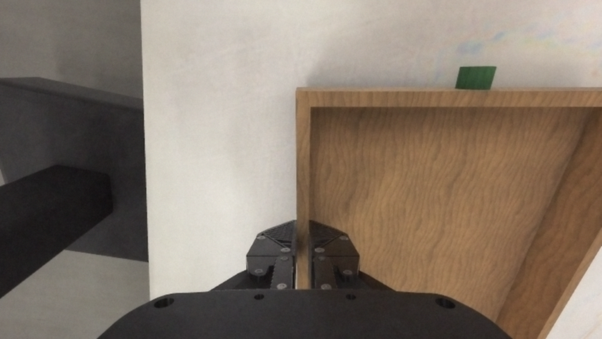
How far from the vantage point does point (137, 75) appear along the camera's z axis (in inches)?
34.43

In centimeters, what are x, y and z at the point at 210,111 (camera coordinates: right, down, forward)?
(-7.0, -4.4, 18.2)

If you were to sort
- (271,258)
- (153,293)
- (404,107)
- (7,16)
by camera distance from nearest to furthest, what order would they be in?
(271,258)
(404,107)
(153,293)
(7,16)

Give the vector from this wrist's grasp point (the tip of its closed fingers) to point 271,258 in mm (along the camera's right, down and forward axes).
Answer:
(-15, -10, -72)

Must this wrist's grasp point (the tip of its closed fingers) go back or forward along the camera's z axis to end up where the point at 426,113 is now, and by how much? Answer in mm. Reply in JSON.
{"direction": "back", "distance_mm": 20}

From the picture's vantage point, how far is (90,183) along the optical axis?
2.187 feet

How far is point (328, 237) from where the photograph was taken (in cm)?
14.3

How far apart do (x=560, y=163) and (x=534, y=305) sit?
0.413 feet

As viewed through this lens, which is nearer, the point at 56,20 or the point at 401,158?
the point at 401,158

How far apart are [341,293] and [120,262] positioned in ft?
5.14

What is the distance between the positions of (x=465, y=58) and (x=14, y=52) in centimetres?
137.9

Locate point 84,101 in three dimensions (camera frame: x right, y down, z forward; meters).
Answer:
(-0.602, -0.188, 0.654)

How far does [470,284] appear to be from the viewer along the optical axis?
0.741 feet

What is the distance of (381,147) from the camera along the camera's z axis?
0.17 meters

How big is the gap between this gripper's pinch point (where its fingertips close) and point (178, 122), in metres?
0.13

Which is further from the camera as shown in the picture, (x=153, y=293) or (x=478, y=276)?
(x=153, y=293)

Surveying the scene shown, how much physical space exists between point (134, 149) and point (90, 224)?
25.2 centimetres

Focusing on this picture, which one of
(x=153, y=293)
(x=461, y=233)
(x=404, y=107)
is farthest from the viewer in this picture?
(x=153, y=293)

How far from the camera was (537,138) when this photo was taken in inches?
6.75

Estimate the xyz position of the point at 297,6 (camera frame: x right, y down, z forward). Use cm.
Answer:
(-0.2, -10.7, 15.5)

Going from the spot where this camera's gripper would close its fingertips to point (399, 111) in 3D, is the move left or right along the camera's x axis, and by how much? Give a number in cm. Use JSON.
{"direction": "right", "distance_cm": 6.8}

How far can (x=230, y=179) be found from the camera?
8.00 inches

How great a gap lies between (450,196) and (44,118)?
0.97 metres

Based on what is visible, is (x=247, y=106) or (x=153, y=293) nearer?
(x=247, y=106)

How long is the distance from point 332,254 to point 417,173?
0.11 metres

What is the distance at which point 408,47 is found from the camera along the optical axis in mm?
164

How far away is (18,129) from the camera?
0.67 metres
